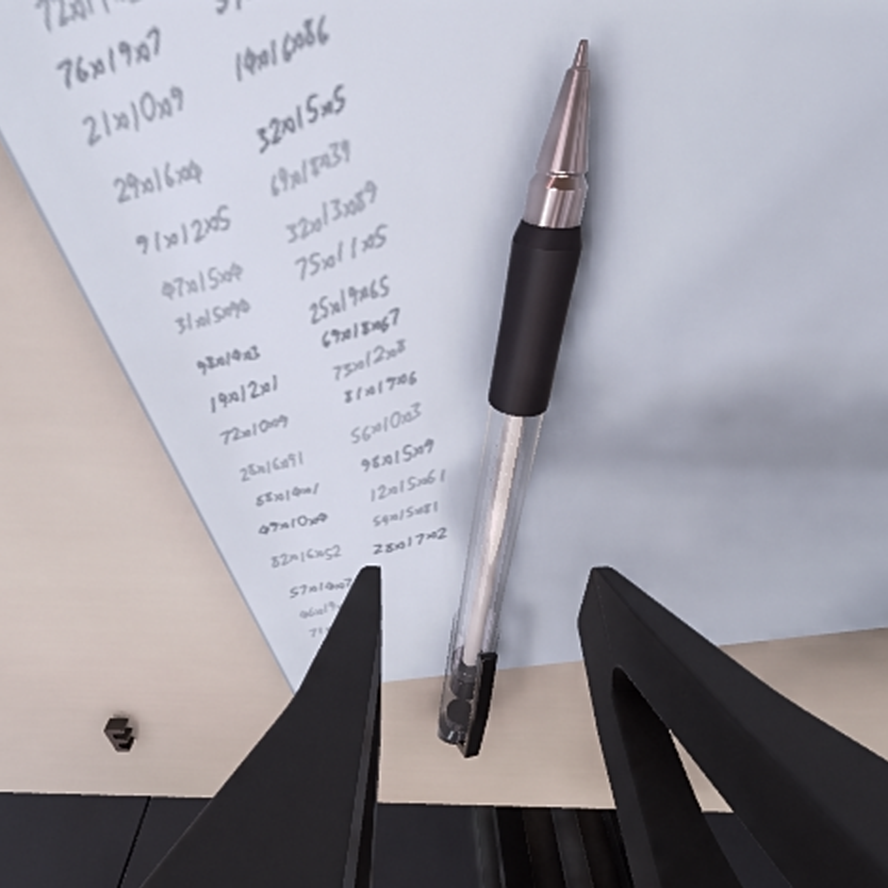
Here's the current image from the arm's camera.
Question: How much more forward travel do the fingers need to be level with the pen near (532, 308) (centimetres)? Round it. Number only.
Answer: 2

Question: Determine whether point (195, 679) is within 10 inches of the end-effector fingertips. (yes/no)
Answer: Yes

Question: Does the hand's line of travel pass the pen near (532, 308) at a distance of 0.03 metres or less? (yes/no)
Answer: No

